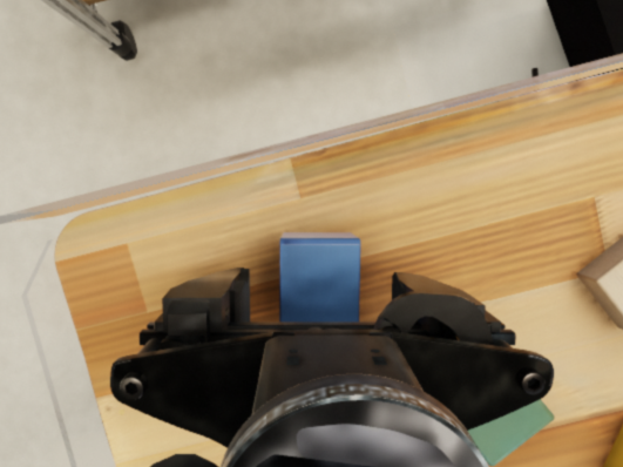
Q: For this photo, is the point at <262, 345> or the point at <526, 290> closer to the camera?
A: In the comparison between the point at <262, 345> and the point at <526, 290>, the closer to the camera is the point at <262, 345>.
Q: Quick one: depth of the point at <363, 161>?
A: The point at <363, 161> has a depth from the camera of 19.7 cm.
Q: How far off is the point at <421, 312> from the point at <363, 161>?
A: The 3D distance between the point at <363, 161> and the point at <421, 312> comes to 9.3 cm.
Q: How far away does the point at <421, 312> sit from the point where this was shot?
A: The camera is separated from the point at <421, 312> by 11.8 cm.
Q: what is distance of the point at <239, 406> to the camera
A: Looking through the camera, the point at <239, 406> is about 11.1 cm away.
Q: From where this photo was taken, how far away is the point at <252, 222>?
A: The distance from the camera to the point at <252, 222> comes out to 19.8 cm.
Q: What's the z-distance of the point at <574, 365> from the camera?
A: From where the picture was taken, the point at <574, 365> is about 20.8 cm away.
